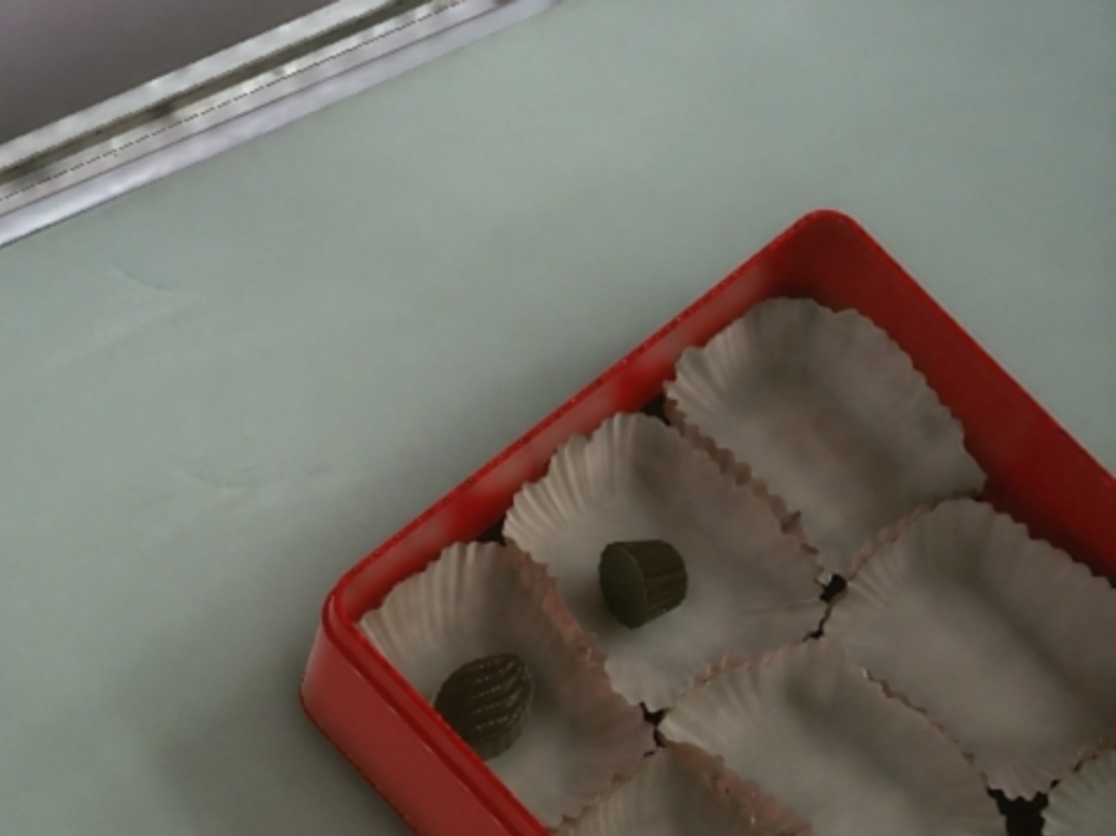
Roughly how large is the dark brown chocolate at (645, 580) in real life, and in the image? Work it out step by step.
True size: about 2.6 cm
Opposite edges: (602, 591), (686, 570)
Size in the image = sqrt((686 - 602)^2 + (591 - 570)^2) = 87 px
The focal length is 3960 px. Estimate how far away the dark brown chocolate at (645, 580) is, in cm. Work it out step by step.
Distance from the camera = focal length * true size / size in the image = 3960 * 2.6 / 87 = 118.3 cm
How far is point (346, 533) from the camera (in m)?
1.123
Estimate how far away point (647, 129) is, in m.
1.191
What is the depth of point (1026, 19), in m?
1.226
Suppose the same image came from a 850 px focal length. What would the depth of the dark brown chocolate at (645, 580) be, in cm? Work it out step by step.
Distance from the camera = focal length * true size / size in the image = 850 * 2.6 / 87 = 25.4 cm
